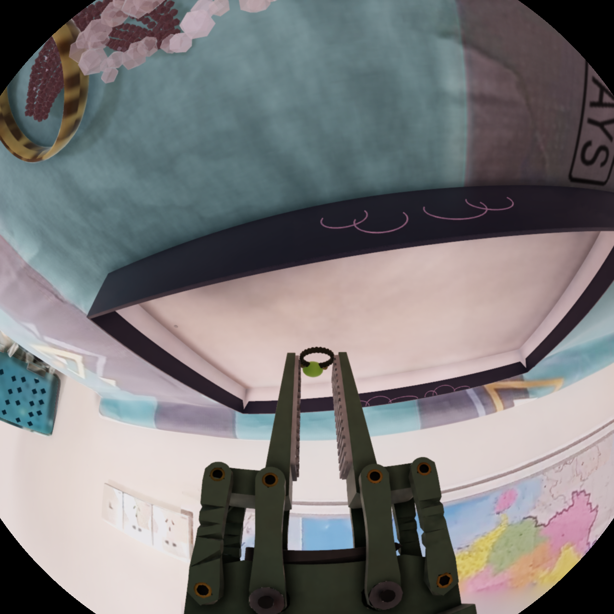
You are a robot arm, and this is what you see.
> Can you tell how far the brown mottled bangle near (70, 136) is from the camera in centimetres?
I'd say 4.9 centimeters.
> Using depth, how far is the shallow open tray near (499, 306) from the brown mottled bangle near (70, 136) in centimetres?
About 24.6 centimeters.
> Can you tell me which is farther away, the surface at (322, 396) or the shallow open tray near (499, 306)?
The surface at (322, 396) sits farther back.
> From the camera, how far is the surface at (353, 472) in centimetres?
The surface at (353, 472) sits about 8.6 centimeters away.
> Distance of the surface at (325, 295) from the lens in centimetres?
It's about 13.5 centimeters away.
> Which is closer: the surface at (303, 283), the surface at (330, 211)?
The surface at (330, 211), it seems.
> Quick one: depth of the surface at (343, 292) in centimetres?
Its depth is about 13.3 centimeters.
